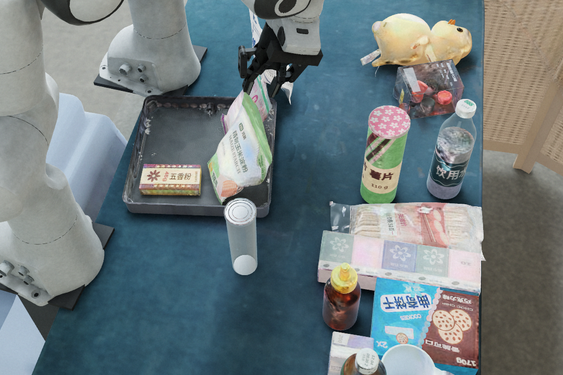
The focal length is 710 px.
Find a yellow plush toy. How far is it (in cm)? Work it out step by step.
Location: (412, 44)
Opposite edges: (378, 46), (470, 33)
Size in pixels = √((470 - 378)² + (46 - 33)²) = 93 px
Actual size ≈ 19.6 cm
Distance from the camera = focal length · actual size / size in pixels = 710 · 19.6 / 93 = 149.6 cm
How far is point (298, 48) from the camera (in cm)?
117.1
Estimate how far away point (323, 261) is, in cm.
120.2
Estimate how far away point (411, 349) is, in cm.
104.9
